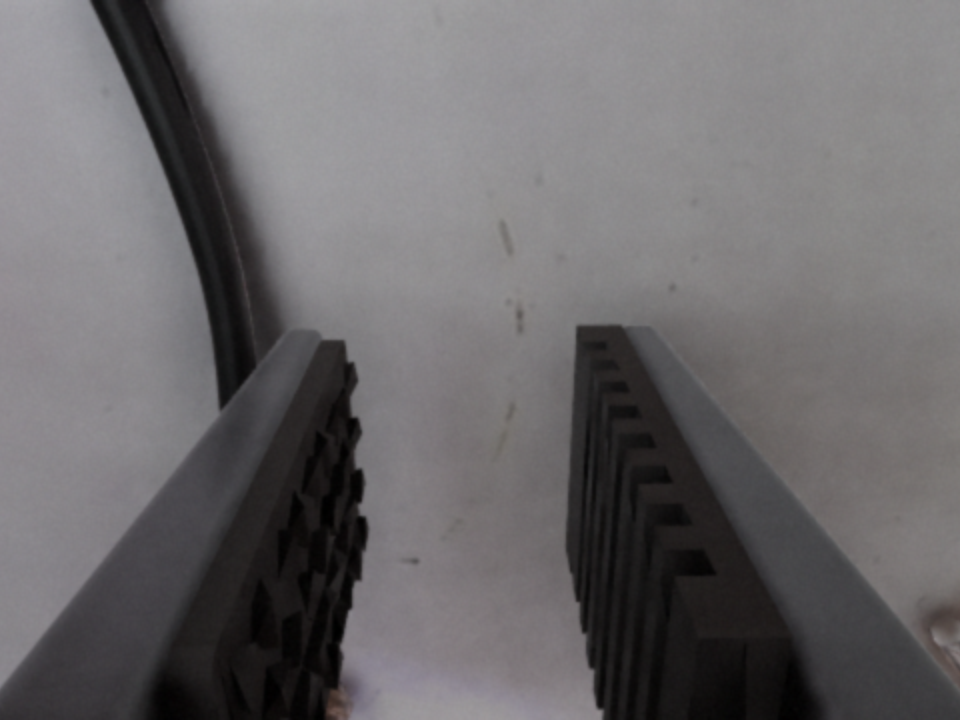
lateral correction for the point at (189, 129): Left by 3 centimetres
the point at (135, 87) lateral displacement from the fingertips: Left by 3 centimetres
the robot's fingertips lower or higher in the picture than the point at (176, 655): Higher
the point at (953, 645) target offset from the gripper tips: Right by 7 centimetres, down by 5 centimetres and forward by 2 centimetres
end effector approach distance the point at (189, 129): 2 centimetres
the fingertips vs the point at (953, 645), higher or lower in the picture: Higher
